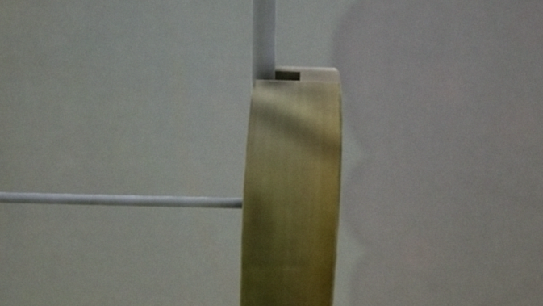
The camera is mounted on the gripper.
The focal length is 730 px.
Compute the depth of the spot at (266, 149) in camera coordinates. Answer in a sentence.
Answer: From where the picture was taken, the spot at (266, 149) is about 0.090m away.
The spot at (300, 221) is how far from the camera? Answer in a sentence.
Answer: Seen from the camera, the spot at (300, 221) lies at a depth of 0.088m.
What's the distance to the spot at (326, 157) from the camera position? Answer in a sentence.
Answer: By my estimate, the spot at (326, 157) is 0.089m from the camera.
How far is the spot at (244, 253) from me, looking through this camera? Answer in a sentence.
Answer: The spot at (244, 253) has a depth from the camera of 0.090m.
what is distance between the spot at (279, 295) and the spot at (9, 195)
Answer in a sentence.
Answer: The vector from the spot at (279, 295) to the spot at (9, 195) has a length of 0.049m.
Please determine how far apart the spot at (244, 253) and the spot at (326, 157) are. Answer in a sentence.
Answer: The estimated distance from the spot at (326, 157) to the spot at (244, 253) is 0.016m.
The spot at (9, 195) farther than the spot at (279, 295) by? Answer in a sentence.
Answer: The additional distance from the camera to the spot at (9, 195), beyond the spot at (279, 295), is 0.023m.
